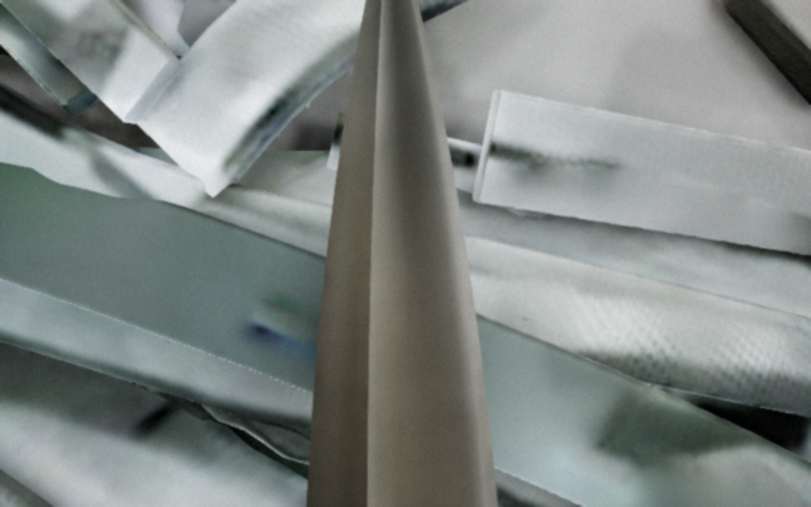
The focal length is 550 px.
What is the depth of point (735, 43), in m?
0.191
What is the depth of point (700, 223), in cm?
15.4
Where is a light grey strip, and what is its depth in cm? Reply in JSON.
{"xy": [588, 143], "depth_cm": 14.3}
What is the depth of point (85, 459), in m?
0.155
